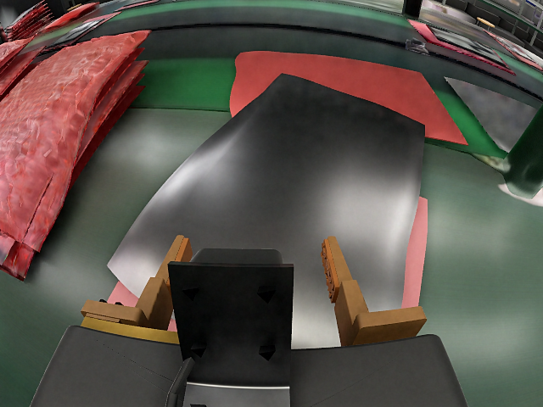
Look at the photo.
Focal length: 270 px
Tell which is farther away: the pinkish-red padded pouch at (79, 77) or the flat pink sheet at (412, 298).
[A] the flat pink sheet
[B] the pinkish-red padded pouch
B
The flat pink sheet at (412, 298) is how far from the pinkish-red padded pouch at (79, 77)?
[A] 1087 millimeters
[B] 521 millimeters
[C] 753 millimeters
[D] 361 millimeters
D
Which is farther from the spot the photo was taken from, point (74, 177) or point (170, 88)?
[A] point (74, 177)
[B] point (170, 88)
B
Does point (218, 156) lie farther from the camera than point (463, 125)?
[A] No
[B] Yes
A
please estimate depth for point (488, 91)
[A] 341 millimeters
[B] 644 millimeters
A
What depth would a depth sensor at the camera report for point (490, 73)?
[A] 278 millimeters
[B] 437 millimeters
B
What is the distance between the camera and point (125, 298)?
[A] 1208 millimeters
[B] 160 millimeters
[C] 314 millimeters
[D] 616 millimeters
B
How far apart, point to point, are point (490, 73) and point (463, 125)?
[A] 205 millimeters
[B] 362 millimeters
B
